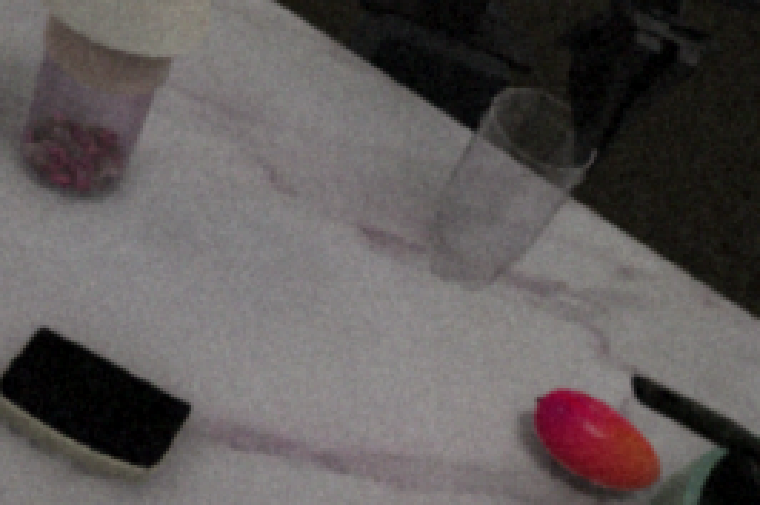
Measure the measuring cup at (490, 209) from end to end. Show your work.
True size ~ 17.0 cm
Opposite edges: (443, 281), (562, 102)
Size in pixels = sqrt((562 - 443)**2 + (281 - 102)**2) = 215 px
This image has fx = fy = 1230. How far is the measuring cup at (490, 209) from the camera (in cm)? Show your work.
Distance = focal length * true size / size in pixels = 1230 * 17.0 / 215 = 97.3 cm
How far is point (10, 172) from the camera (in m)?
0.900
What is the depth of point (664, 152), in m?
2.734
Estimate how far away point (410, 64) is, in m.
1.271
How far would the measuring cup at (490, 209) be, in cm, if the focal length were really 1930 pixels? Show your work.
Distance = focal length * true size / size in pixels = 1930 * 17.0 / 215 = 152.6 cm
